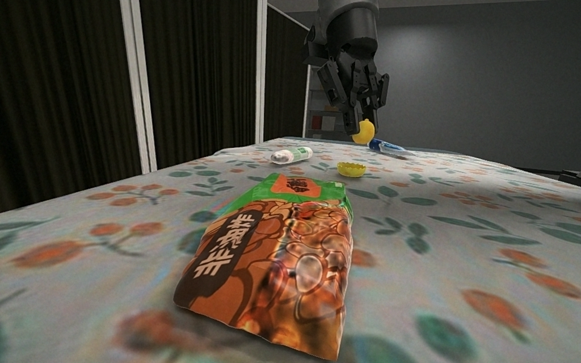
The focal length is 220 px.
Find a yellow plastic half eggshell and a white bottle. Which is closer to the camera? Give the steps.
Yellow plastic half eggshell: at (360, 170), depth ≈ 34.6 cm
White bottle: at (298, 155), depth ≈ 43.4 cm
Depths: 34.6 < 43.4
Answer: yellow plastic half eggshell
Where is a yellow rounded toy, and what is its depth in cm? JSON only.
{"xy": [358, 138], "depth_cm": 33.2}
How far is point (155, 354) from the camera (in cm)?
8.4
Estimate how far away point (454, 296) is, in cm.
12.3
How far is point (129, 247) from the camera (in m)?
0.15
